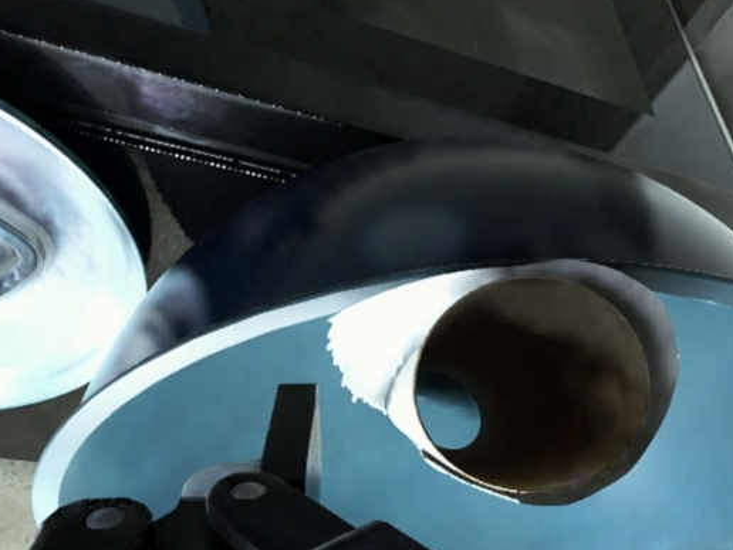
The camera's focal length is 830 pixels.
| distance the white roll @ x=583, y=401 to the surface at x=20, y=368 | 30.4 centimeters |
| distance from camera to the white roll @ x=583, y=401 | 20.4 centimeters |
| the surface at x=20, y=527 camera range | 52.1 centimeters |
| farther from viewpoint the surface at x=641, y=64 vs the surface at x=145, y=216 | The surface at x=641, y=64 |
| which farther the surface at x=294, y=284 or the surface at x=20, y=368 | The surface at x=20, y=368 |
